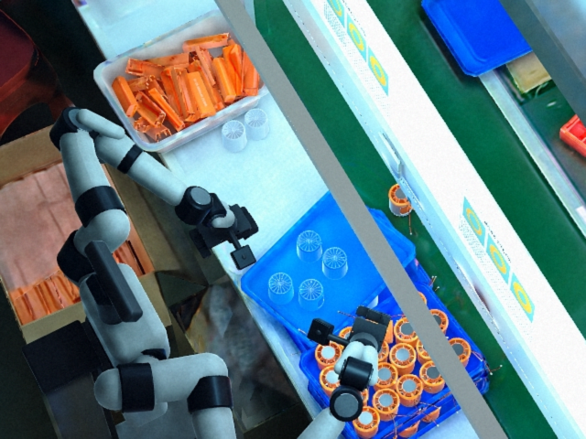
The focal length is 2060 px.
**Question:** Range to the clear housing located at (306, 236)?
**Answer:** 4.59 meters

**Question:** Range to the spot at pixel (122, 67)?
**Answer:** 4.83 meters

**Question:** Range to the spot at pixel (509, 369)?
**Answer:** 4.53 meters

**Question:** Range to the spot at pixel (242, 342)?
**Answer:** 4.98 meters

